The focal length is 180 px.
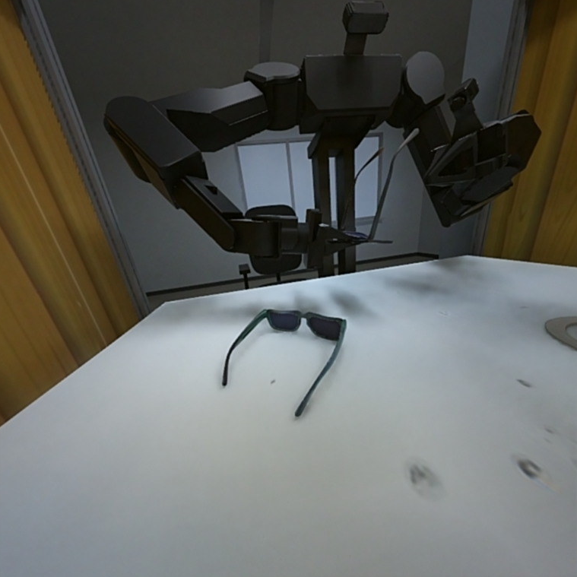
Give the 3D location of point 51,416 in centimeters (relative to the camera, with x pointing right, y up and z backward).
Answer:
(-27.9, -14.9, -21.7)

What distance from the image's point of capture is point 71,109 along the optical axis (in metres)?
0.422

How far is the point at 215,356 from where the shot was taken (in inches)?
11.38

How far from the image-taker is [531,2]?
1.644ft

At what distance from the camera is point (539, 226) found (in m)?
0.566

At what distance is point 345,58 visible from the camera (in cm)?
45.8

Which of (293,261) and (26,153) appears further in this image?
(293,261)

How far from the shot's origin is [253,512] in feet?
0.409

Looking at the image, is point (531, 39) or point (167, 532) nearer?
point (167, 532)

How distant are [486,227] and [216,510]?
1.032 metres

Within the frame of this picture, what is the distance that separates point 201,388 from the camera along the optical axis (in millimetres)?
231

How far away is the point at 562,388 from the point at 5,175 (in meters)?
0.820

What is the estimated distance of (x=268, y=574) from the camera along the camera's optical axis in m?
0.102

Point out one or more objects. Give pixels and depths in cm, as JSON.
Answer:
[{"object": "dark sunglasses", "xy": [376, 218], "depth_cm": 26.4}, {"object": "green framed sunglasses", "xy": [289, 321], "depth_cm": 32.8}, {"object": "display rack", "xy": [553, 325], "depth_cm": 26.3}]

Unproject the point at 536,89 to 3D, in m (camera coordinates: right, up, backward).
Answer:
(0.708, 0.572, -0.527)

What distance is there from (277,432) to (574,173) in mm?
936

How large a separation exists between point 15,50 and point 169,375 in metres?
0.709

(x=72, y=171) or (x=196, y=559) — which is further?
(x=72, y=171)
